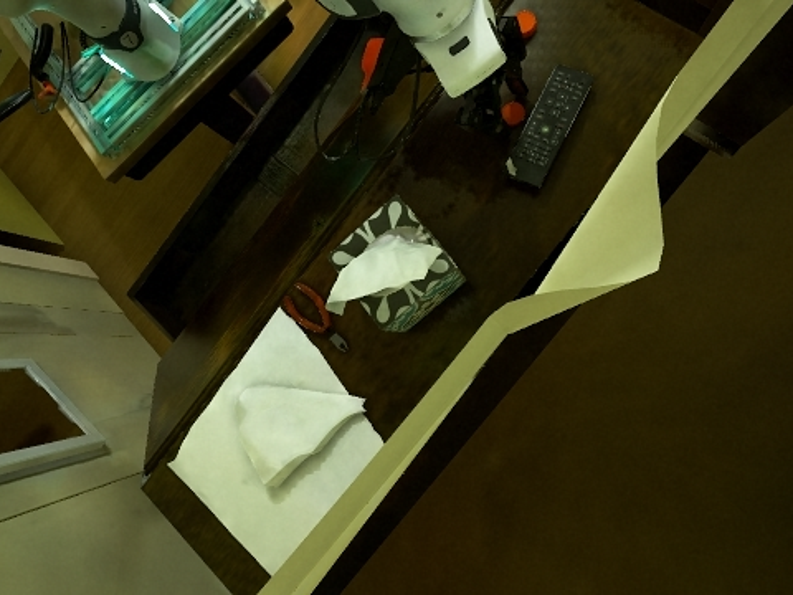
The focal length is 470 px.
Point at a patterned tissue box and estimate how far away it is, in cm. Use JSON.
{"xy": [398, 281], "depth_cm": 42.0}
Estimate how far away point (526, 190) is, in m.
0.648
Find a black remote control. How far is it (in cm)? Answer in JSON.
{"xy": [534, 141], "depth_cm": 62.5}
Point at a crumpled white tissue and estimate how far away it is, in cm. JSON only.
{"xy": [265, 410], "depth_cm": 68.8}
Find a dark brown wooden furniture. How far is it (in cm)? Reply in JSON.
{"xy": [318, 217], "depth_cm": 77.0}
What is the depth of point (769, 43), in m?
0.692
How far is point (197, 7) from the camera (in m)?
1.081
